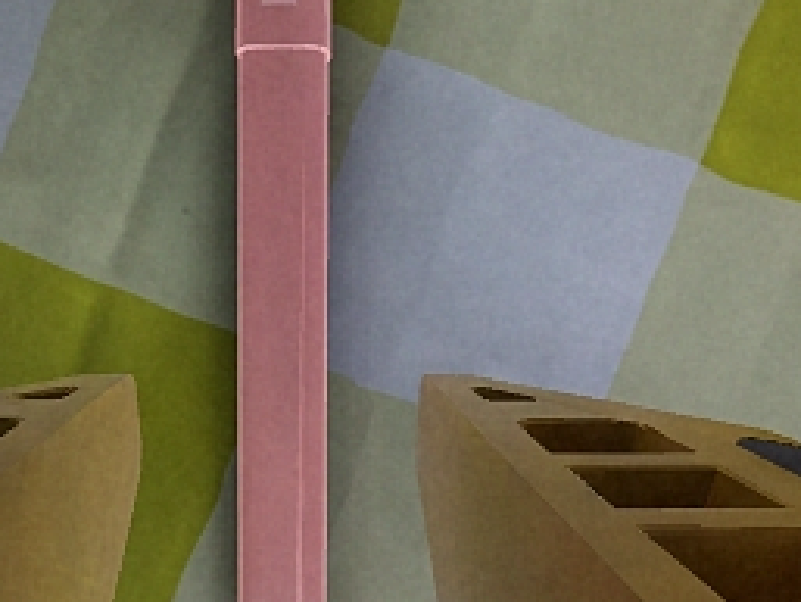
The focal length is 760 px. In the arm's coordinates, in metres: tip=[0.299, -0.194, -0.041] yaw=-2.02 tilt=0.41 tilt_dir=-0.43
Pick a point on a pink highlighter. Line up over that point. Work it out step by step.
Pink highlighter: pixel (278, 151)
Where the gripper would land: (280, 380)
Gap right in the image ≈ 0.000 m
Gap up in the image ≈ 0.034 m
Image right, in the arm's axes = (cos(yaw), sin(yaw)) = (cos(-2.02), sin(-2.02)) = (-0.434, -0.901)
Image up, in the arm's axes = (-sin(yaw), cos(yaw)) = (0.901, -0.434)
Move = gap right × image right + gap up × image up = 0.000 × (-0.434, -0.901) + 0.034 × (0.901, -0.434) = (0.031, -0.015) m
Target = tip + move = (0.299, -0.194) + (0.031, -0.015) = (0.330, -0.209) m
Length of the move = √(0.031² + (-0.015)²) = 0.034 m
Lined up before the move (within 0.02 m)? 0.034 ≥ 0.02, so no
